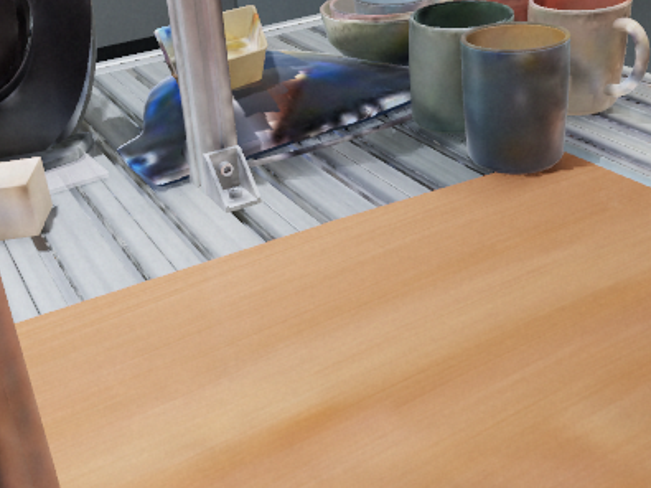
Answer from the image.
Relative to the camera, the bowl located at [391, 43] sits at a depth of 83 cm.
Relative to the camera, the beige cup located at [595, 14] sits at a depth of 71 cm.
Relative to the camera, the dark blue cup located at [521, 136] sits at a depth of 64 cm.
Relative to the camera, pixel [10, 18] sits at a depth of 74 cm.
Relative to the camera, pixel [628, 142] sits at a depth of 70 cm.
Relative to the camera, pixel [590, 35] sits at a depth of 72 cm.
